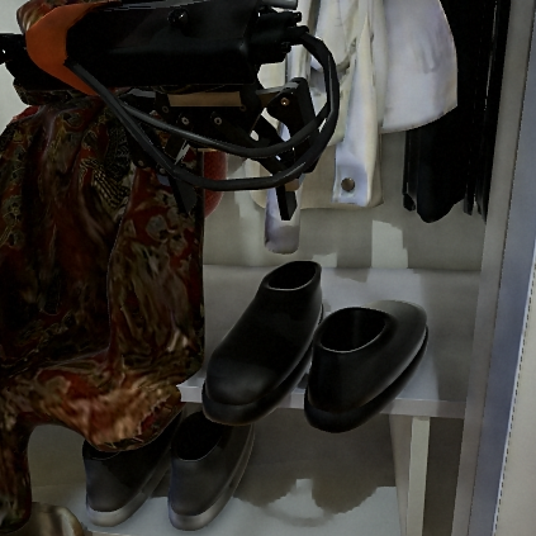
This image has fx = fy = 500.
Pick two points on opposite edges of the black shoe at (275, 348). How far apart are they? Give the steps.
Actual span: about 8.8 cm
Edge pixels: (236, 321), (306, 370)
Span in pixels = sqrt((306 - 236)^2 + (370 - 321)^2) = 85 px
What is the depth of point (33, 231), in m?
0.57
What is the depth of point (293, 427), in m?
0.77
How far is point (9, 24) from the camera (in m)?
0.78
